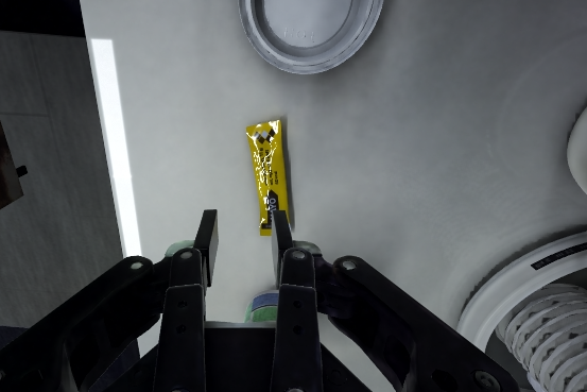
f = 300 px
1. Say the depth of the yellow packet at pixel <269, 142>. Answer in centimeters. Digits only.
24.6
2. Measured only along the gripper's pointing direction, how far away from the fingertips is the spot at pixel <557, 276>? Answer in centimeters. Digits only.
6.3
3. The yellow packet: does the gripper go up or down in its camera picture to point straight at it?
up
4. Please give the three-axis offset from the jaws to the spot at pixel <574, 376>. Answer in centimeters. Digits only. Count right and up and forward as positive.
(24.8, -13.7, 0.9)
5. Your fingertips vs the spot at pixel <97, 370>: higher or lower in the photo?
higher
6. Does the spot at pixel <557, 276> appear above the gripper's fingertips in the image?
no
